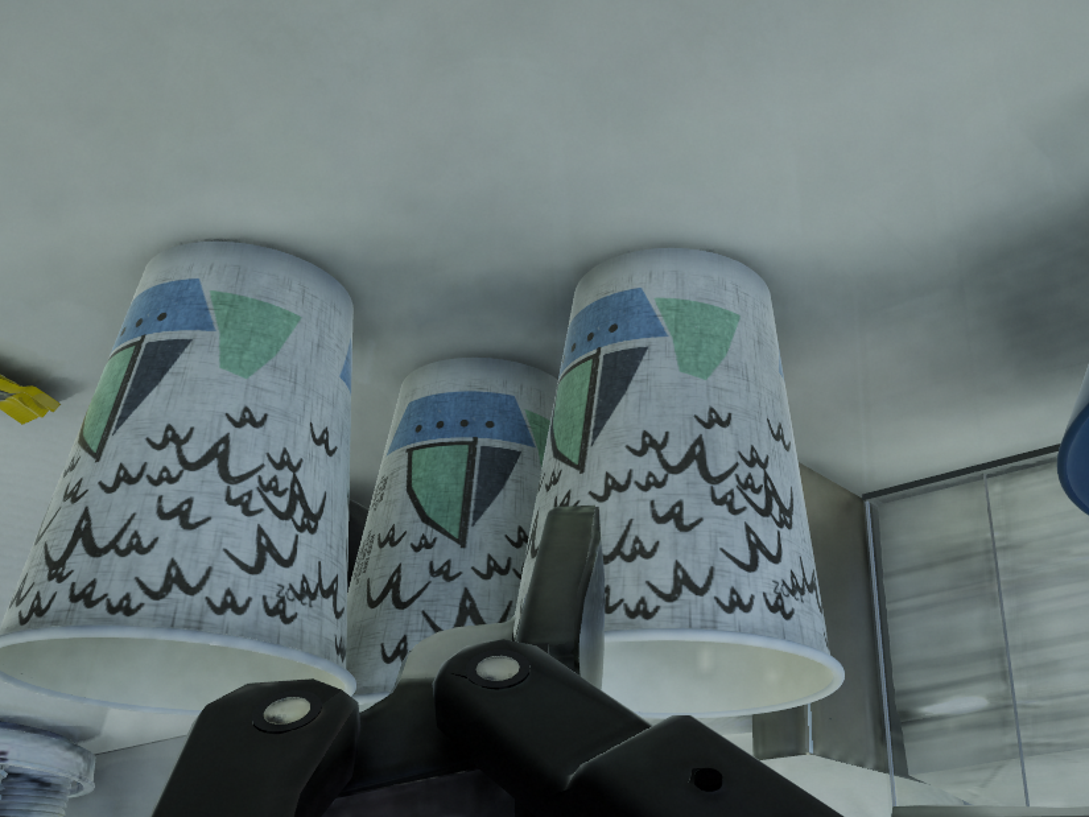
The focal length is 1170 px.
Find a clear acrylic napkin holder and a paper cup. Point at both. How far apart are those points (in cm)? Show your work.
Clear acrylic napkin holder: pixel (927, 631), depth: about 45.2 cm
Paper cup: pixel (248, 536), depth: about 28.3 cm
Offset in the image plane: about 20.5 cm
Depth offset = 45.2 - 28.3 = 16.9 cm
Straight-line distance = sqrt(offset in the image plane^2 + depth offset^2) = sqrt(20.5^2 + 16.9^2) = 26.6 cm
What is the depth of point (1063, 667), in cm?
42.4
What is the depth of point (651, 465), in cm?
28.8
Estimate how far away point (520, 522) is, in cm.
35.6
